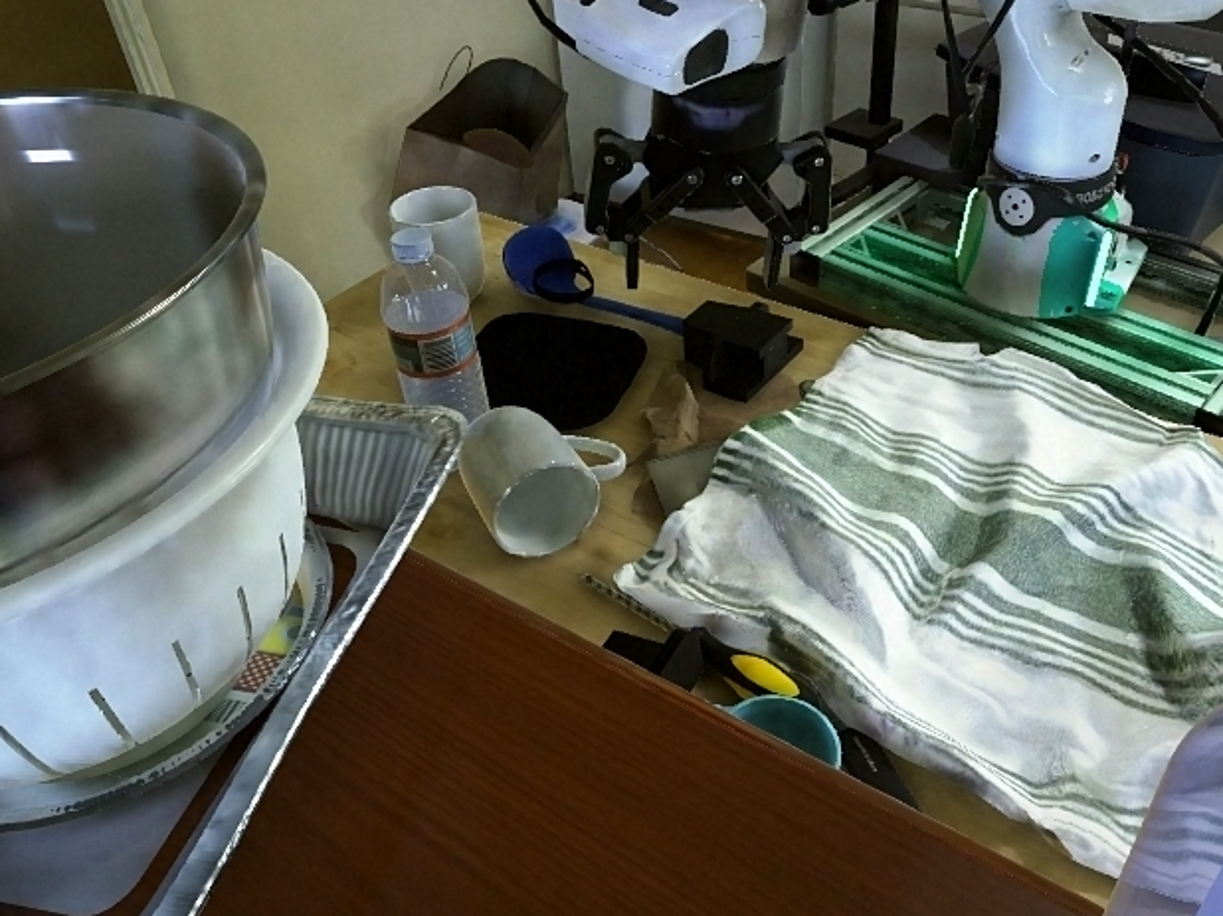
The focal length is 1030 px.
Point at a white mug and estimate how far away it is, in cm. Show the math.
Location: (501, 477)
Opposite edges: (505, 549), (554, 429)
Size in pixels = sqrt((554 - 505)**2 + (549 - 429)**2) = 130 px
Physical size ~ 9.3 cm
Depth = focal length * physical size / size in pixels = 1030 * 9.3 / 130 = 73.7 cm
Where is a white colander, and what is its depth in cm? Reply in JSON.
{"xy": [179, 578], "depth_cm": 35.9}
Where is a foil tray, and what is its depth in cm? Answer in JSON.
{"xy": [44, 855], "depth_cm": 40.7}
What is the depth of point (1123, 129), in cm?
111.2
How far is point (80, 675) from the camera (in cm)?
34.6
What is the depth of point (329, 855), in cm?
40.4
